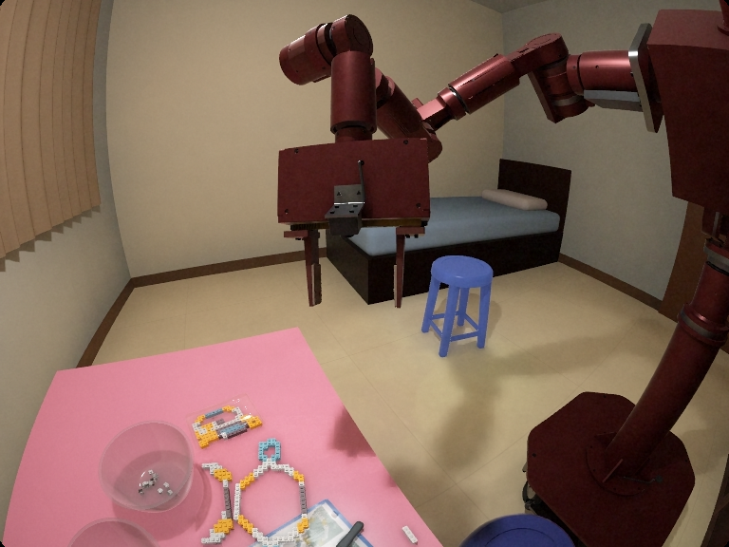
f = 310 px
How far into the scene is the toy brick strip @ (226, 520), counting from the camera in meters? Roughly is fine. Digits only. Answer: 0.25
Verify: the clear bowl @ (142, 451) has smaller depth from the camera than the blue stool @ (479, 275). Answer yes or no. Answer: Yes
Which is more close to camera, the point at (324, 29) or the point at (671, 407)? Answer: point at (324, 29)
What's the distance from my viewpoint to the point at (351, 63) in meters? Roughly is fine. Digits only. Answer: 0.26
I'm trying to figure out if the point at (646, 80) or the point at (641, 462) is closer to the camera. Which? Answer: point at (646, 80)
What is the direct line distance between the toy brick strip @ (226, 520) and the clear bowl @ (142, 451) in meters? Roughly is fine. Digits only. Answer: 0.16
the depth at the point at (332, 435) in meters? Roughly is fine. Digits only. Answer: 0.40
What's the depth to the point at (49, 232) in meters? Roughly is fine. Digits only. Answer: 0.98
